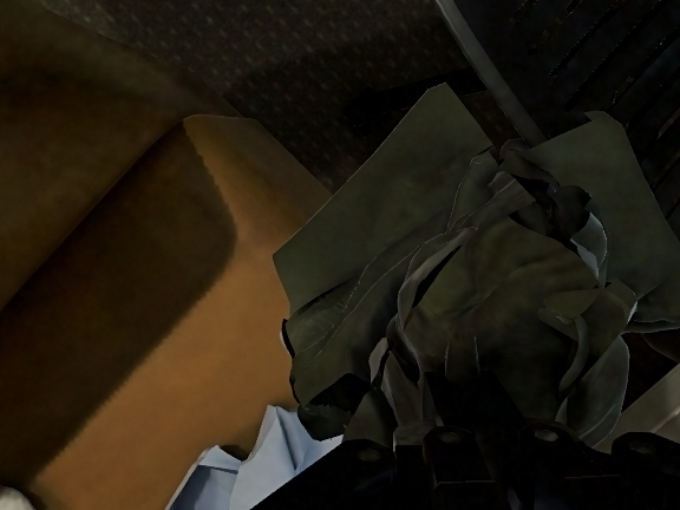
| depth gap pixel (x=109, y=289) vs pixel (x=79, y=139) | 15 cm. |
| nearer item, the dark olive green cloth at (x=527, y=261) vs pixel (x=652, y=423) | The dark olive green cloth at (x=527, y=261). |
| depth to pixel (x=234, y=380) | 50 cm. |
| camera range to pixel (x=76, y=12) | 85 cm. |
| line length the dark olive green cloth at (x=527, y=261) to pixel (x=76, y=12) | 91 cm. |
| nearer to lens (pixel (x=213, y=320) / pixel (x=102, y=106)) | Pixel (x=102, y=106). |
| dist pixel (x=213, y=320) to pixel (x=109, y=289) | 9 cm. |
